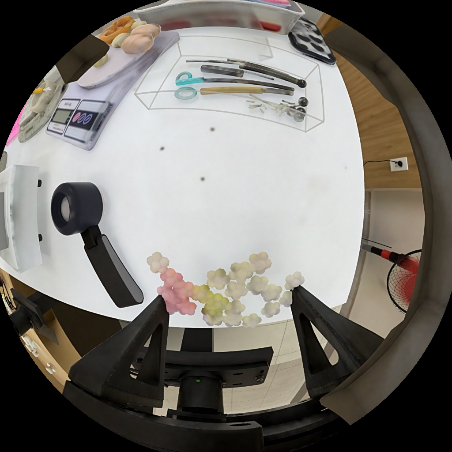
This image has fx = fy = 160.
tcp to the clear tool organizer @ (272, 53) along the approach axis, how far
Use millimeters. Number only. 115
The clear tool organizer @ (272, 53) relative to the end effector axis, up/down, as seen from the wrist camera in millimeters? 208 up
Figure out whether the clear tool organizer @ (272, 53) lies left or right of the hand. right
